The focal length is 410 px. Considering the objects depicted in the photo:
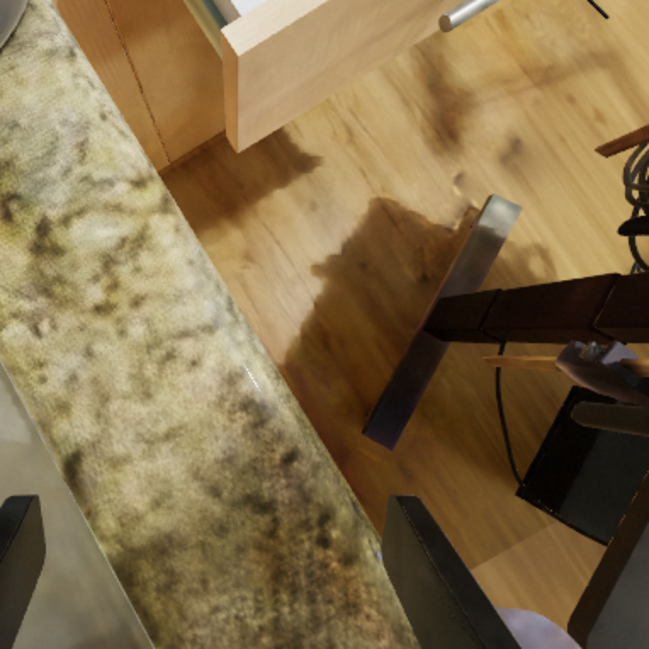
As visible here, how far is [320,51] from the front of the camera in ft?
0.835

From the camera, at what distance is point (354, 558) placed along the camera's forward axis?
166 millimetres

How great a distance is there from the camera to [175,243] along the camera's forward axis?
0.499 feet

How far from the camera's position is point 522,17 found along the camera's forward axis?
1.163 metres

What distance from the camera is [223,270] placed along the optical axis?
974 mm

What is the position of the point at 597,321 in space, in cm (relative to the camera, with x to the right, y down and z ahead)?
(27.0, -1.0, 58.5)

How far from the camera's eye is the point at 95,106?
0.145 metres

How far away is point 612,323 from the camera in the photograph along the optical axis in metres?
0.565

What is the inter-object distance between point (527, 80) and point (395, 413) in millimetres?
864

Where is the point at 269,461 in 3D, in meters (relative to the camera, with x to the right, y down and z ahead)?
(-0.028, 0.050, 0.159)

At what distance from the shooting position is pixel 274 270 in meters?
1.005

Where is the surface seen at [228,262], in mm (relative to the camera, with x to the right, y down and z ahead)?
(-271, -160, 977)

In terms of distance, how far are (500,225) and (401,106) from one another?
0.371 m

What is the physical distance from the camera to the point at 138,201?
14.8 centimetres

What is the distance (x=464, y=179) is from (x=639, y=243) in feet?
1.349
